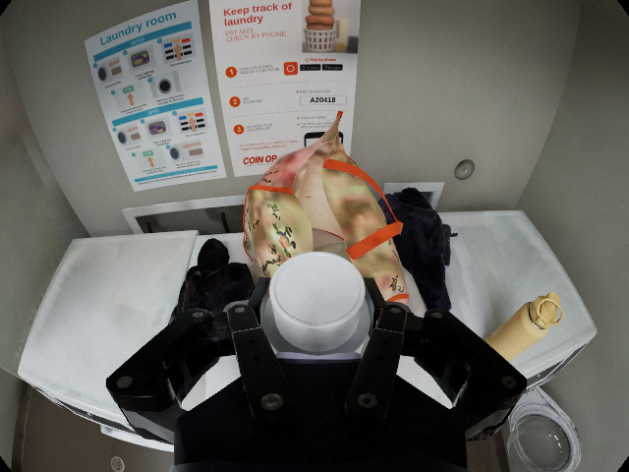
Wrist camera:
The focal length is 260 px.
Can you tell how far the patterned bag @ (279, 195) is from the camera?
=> 516 millimetres
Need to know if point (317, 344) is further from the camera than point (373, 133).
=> No
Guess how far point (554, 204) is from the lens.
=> 872 millimetres
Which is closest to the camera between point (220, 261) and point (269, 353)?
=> Point (269, 353)
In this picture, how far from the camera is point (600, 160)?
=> 573 millimetres
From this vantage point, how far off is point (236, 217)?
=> 1030 millimetres
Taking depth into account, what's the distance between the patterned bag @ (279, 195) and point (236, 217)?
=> 569 millimetres
